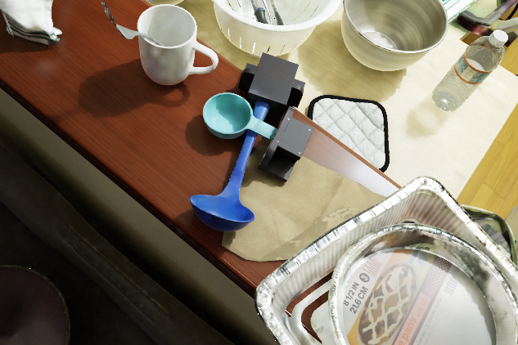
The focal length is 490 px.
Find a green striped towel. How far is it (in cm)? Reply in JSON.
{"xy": [36, 24], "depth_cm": 72.0}
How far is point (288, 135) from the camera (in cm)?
68.0
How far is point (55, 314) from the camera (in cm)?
101.4
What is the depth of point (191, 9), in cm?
104.3
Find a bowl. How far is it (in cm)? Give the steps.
Pixel: (413, 16)
Edges: (341, 21), (448, 21)
Size in pixels = 448 - 341 = 107 px
Real size ≈ 21.3 cm
Distance = focal length * real size / size in pixels = 490 * 21.3 / 107 = 97.5 cm
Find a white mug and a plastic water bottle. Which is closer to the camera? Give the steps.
White mug: at (176, 42), depth ≈ 75.6 cm
Plastic water bottle: at (485, 62), depth ≈ 86.8 cm
Comparison: 75.6 < 86.8
Closer: white mug
